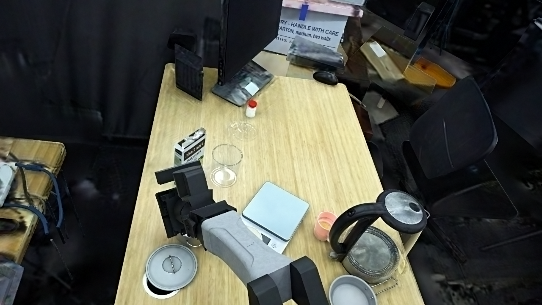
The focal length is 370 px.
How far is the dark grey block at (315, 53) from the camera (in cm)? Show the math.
Actual size ≈ 25.1 cm
Opposite edges: (290, 47), (343, 60)
Size in pixels = sqrt((343 - 290)^2 + (60 - 47)^2) = 55 px
Distance = focal length * actual size / size in pixels = 370 * 25.1 / 55 = 168.9 cm
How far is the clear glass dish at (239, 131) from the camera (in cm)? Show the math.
Actual size ≈ 8.8 cm
Opposite edges: (232, 132), (257, 132)
Size in pixels = 257 - 232 = 25 px
Distance = focal length * actual size / size in pixels = 370 * 8.8 / 25 = 130.2 cm
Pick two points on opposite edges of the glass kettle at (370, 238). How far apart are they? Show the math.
Actual size ≈ 25.9 cm
Opposite edges: (346, 270), (406, 192)
Size in pixels = sqrt((406 - 346)^2 + (270 - 192)^2) = 98 px
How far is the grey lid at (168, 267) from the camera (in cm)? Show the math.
Actual size ≈ 12.1 cm
Opposite edges: (145, 267), (197, 267)
Size in pixels = 197 - 145 = 52 px
Distance = focal length * actual size / size in pixels = 370 * 12.1 / 52 = 86.1 cm
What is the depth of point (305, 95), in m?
1.497
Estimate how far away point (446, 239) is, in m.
2.054
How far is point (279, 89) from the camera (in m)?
1.494
